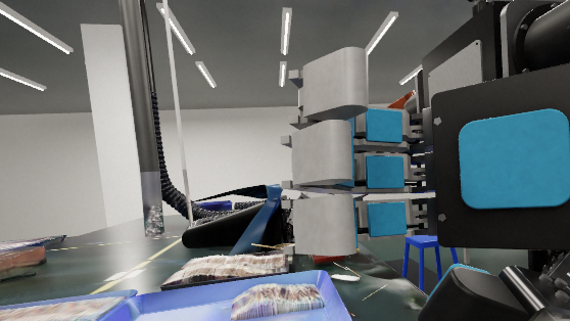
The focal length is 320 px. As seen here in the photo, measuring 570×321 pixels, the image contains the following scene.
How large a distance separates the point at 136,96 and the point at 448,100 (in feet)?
5.44

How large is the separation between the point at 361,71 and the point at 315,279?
54.8cm

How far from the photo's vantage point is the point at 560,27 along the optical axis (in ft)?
1.47

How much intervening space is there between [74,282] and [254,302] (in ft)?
2.00

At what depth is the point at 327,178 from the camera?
12.8 centimetres

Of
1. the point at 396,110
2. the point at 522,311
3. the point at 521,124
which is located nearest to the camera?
the point at 522,311

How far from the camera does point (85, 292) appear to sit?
795 millimetres

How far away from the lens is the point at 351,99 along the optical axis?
13.2 centimetres

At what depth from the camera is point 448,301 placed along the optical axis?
0.09 metres

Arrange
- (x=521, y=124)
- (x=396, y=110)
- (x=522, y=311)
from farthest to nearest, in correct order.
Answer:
(x=396, y=110), (x=521, y=124), (x=522, y=311)

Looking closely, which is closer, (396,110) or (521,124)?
(521,124)

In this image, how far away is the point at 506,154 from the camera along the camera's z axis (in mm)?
161

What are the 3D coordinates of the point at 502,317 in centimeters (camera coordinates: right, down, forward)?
(6.8, 4.9, 8.3)

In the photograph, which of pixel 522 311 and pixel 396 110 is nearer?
pixel 522 311

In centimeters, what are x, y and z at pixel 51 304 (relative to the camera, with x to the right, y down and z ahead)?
(-40.7, 27.0, 65.9)

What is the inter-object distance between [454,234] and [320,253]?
4.07 inches

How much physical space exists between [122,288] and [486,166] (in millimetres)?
832

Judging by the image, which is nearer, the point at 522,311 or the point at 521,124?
the point at 522,311

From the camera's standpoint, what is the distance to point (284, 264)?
77.0cm

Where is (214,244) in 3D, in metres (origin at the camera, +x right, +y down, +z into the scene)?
(-0.213, 0.291, 1.116)

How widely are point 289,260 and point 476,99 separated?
63.8 centimetres

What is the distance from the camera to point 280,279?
2.014 feet

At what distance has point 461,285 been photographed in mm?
86
